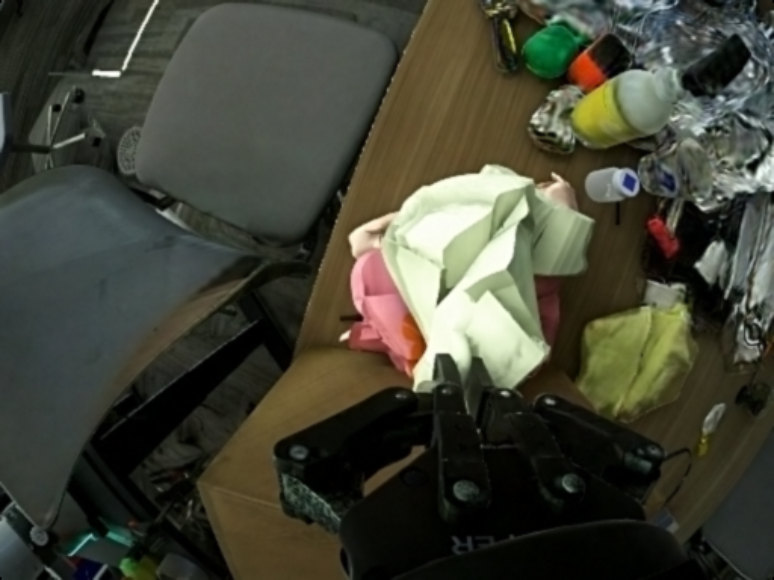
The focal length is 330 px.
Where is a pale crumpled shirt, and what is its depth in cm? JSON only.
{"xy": [455, 274], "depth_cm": 16.7}
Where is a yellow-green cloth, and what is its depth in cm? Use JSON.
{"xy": [611, 354], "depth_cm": 35.2}
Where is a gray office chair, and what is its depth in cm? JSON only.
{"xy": [301, 109], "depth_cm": 49.1}
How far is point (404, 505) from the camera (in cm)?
6.8
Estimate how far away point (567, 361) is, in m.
0.391
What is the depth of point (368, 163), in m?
0.361
